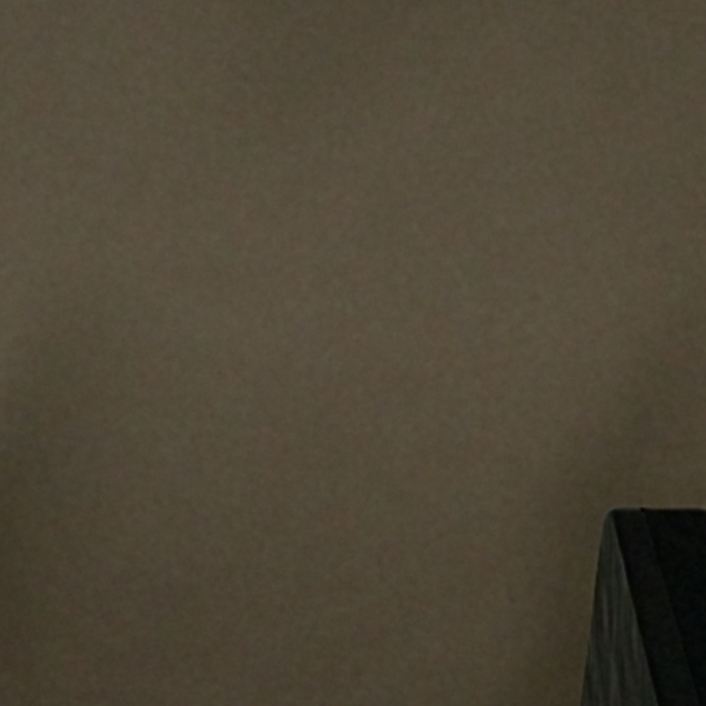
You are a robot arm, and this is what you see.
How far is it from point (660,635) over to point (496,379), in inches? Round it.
Approx. 3 inches.

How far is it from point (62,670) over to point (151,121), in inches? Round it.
Approx. 3 inches.

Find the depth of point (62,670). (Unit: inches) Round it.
Approx. 6 inches.

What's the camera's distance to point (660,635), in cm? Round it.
Approx. 7 centimeters.

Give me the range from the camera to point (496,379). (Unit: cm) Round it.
Approx. 13 centimeters.

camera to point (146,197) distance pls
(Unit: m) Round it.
Approx. 0.12 meters.

